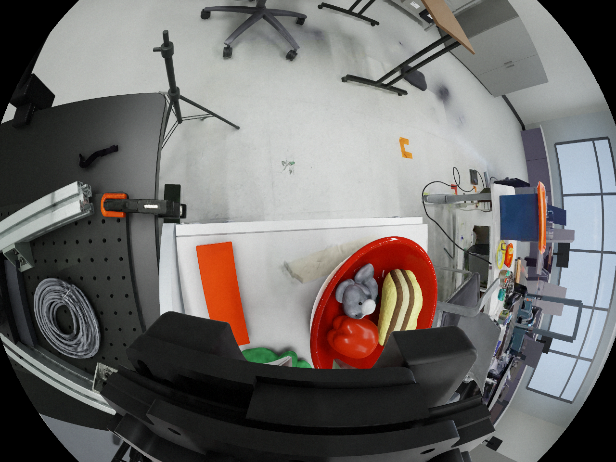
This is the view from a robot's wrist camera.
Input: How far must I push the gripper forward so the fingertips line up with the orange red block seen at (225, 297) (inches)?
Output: roughly 1.3 in
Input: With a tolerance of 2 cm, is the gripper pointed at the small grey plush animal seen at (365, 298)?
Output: no
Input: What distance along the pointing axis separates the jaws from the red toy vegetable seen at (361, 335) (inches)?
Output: roughly 2.1 in
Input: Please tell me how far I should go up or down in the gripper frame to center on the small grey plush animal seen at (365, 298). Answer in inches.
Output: up by 0.5 in
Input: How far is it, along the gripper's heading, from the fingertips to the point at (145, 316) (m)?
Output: roughly 0.079 m
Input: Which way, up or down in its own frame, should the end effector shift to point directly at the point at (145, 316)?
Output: down
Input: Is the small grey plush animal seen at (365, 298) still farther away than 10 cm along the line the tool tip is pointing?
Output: no
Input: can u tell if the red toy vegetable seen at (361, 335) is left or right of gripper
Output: right
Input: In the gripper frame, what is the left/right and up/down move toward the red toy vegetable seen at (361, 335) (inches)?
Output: right by 1.7 in, down by 0.9 in
